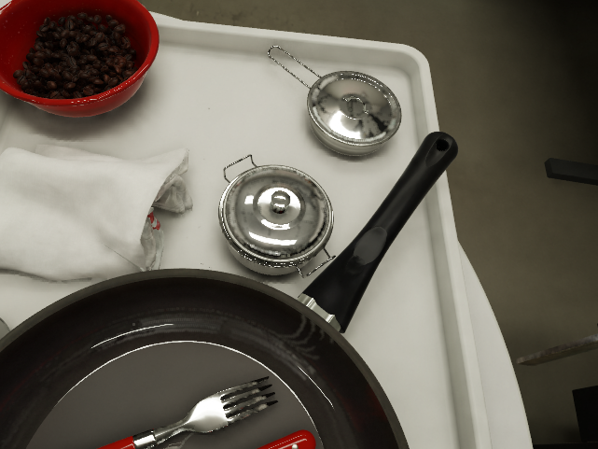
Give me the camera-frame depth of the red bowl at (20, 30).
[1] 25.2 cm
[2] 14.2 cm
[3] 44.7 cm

[3] 44.7 cm

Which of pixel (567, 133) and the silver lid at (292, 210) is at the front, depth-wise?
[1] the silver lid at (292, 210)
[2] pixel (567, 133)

[1] the silver lid at (292, 210)

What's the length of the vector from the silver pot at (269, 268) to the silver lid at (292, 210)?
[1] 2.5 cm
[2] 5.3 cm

[2] 5.3 cm

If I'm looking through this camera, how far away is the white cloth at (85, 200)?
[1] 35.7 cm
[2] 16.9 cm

[1] 35.7 cm

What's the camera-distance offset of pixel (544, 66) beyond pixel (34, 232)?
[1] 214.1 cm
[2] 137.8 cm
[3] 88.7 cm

[2] 137.8 cm

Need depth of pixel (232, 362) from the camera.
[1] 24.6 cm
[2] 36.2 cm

[2] 36.2 cm

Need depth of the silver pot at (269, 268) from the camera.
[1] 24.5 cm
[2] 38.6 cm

[2] 38.6 cm

